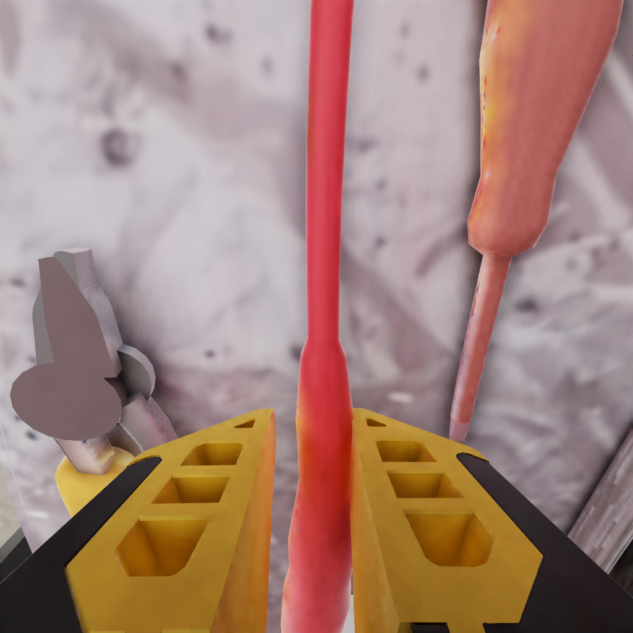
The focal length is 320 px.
How far does the red screwdriver near 326,491 lie from the point of view of this shot (millimetres)? Tell me briefly.
=> I'd say 83mm.
What's the camera depth reading for the yellow handled pliers near 76,344 (millimetres)? Tell me briefly.
=> The depth is 87mm.
Kindly provide the distance between the yellow handled pliers near 76,344 and the red screwdriver near 326,491. I need it in millimetres. Tell me briefly.
=> About 79mm apart.
